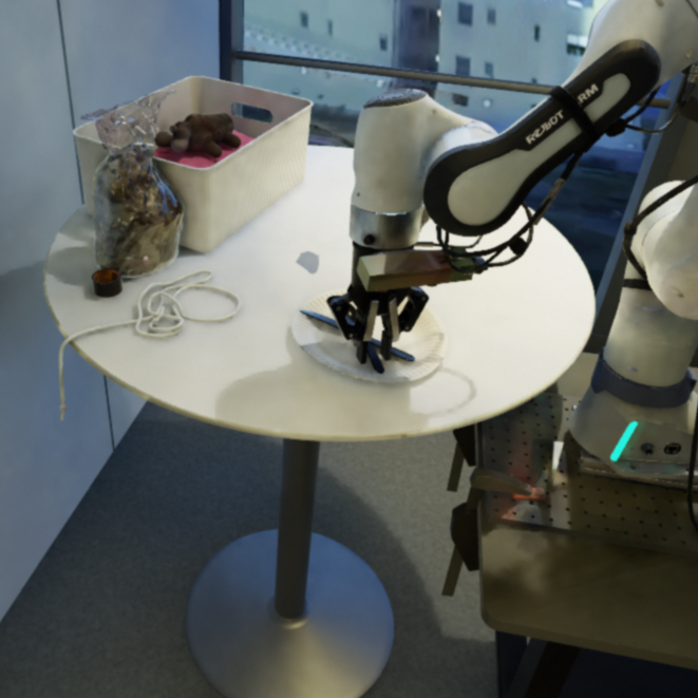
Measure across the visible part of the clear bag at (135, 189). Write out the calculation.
Physical size: about 26.8 cm
Edge pixels: (127, 101), (144, 275)
Size in the image = sqrt((144 - 127)^2 + (275 - 101)^2) = 175 px
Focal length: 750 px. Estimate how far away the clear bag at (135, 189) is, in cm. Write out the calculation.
Depth = focal length * physical size / size in the image = 750 * 26.8 / 175 = 114.9 cm
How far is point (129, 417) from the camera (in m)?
2.46
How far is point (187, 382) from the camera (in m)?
1.00
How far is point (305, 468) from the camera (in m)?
1.56
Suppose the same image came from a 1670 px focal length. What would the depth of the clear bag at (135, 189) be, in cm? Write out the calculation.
Depth = focal length * physical size / size in the image = 1670 * 26.8 / 175 = 255.7 cm
